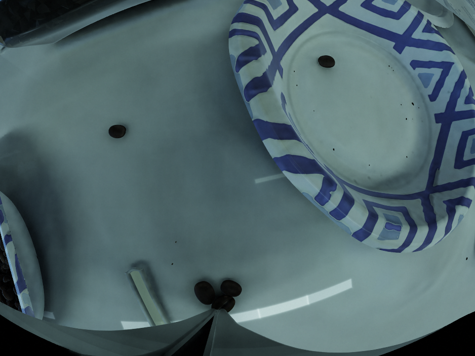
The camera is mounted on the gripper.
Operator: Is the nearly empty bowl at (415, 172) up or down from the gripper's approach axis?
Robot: It's up in the gripper's frame.
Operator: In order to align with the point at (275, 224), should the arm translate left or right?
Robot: For the point at (275, 224), it's right.
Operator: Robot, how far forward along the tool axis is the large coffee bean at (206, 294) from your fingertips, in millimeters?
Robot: It's 7mm.
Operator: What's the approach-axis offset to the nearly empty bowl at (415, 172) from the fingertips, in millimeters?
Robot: The nearly empty bowl at (415, 172): 24mm.
